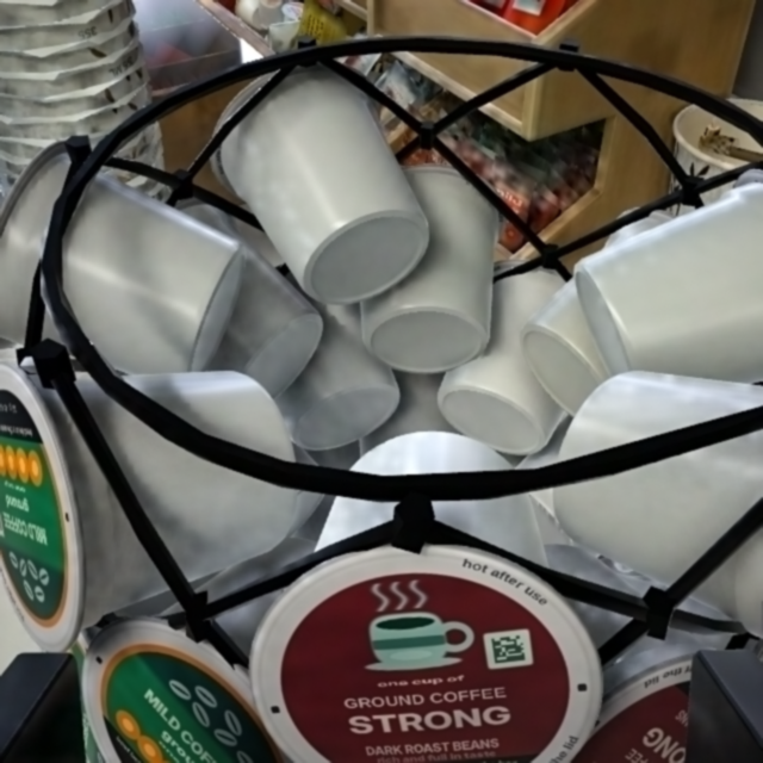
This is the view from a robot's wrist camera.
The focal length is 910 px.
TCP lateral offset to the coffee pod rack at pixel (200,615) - Left 0.028 m.
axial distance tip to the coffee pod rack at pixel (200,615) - 0.009 m.
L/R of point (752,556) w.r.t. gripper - Right.
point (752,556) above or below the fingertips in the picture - Above.
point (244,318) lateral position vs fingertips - Left 0.035 m.
